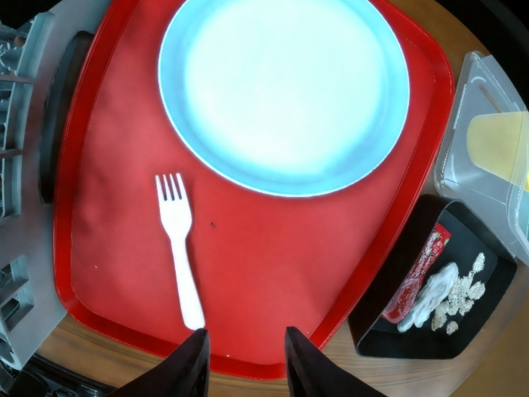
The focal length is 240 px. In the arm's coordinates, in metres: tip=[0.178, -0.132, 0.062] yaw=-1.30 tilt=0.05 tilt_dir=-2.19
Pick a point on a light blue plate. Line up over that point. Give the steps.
Light blue plate: at (299, 36)
Going straight down, the gripper lands at: (241, 234)
Error right in the image ≈ 0.048 m
Error up in the image ≈ 0.160 m
Image right, in the arm's axes = (cos(yaw), sin(yaw)) = (cos(-1.30), sin(-1.30)) = (0.267, -0.964)
Image up, in the arm's axes = (-sin(yaw), cos(yaw)) = (0.964, 0.267)
Move = error right × image right + error up × image up = 0.048 × (0.267, -0.964) + 0.160 × (0.964, 0.267) = (0.167, -0.004) m
Goal = tip + move = (0.178, -0.132) + (0.167, -0.004) = (0.345, -0.136) m
Length of the move = √(0.167² + (-0.004)²) = 0.167 m
Lined up before moving (within 0.02 m)? 0.167 ≥ 0.02, so no
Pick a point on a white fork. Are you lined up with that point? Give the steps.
White fork: at (181, 226)
Going straight down, the gripper lands at: (241, 234)
Error right in the image ≈ -0.049 m
Error up in the image ≈ 0.010 m
Image right, in the arm's axes = (cos(yaw), sin(yaw)) = (cos(-1.30), sin(-1.30)) = (0.267, -0.964)
Image up, in the arm's axes = (-sin(yaw), cos(yaw)) = (0.964, 0.267)
Move = error right × image right + error up × image up = -0.049 × (0.267, -0.964) + 0.010 × (0.964, 0.267) = (-0.003, 0.050) m
Goal = tip + move = (0.178, -0.132) + (-0.003, 0.050) = (0.175, -0.082) m
Length of the move = √((-0.003)² + 0.050²) = 0.050 m
Lined up (within 0.02 m)? 0.050 ≥ 0.02, so no
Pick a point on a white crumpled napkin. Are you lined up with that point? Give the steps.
White crumpled napkin: at (429, 292)
Going straight down, the gripper lands at: (241, 234)
Error right in the image ≈ 0.215 m
Error up in the image ≈ -0.074 m
Image right, in the arm's axes = (cos(yaw), sin(yaw)) = (cos(-1.30), sin(-1.30)) = (0.267, -0.964)
Image up, in the arm's axes = (-sin(yaw), cos(yaw)) = (0.964, 0.267)
Move = error right × image right + error up × image up = 0.215 × (0.267, -0.964) + (-0.074) × (0.964, 0.267) = (-0.014, -0.227) m
Goal = tip + move = (0.178, -0.132) + (-0.014, -0.227) = (0.164, -0.359) m
Length of the move = √((-0.014)² + (-0.227)²) = 0.227 m
Lined up (within 0.02 m)? 0.227 ≥ 0.02, so no
